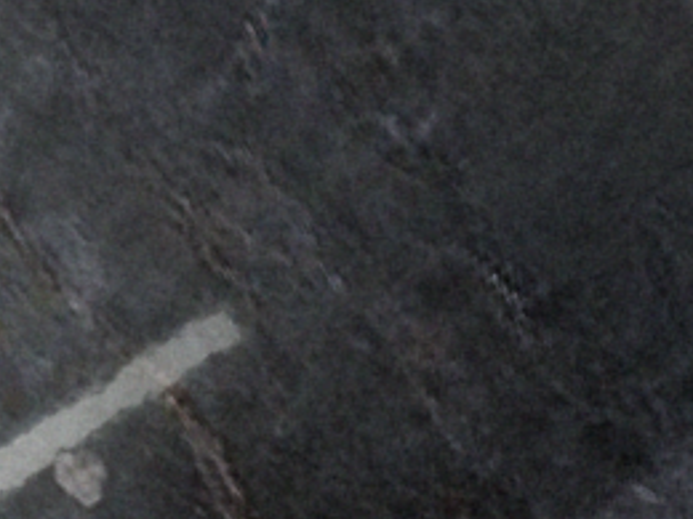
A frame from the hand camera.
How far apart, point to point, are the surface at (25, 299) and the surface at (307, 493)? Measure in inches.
1.8 inches.

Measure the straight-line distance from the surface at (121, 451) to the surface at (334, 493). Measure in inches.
1.1 inches.

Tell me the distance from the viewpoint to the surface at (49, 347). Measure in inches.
5.5 inches.

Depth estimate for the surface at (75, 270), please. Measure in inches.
5.4 inches.

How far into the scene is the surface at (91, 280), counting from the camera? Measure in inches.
5.4 inches.

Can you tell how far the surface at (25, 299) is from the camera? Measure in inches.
5.4 inches.

